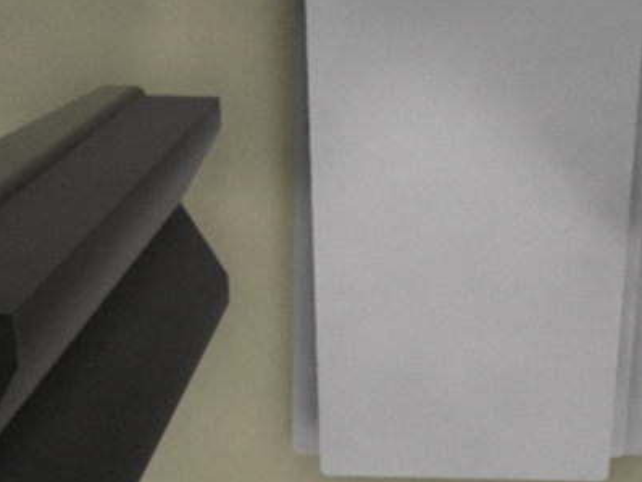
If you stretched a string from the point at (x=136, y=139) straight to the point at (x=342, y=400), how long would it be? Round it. 5 centimetres
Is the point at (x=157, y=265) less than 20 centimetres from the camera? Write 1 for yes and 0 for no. 1
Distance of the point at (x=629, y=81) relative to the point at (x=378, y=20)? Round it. 3 centimetres
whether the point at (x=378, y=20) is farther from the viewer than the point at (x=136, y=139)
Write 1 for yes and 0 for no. 1
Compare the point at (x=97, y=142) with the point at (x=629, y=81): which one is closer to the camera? the point at (x=97, y=142)
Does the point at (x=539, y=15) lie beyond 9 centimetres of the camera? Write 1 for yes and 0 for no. 1
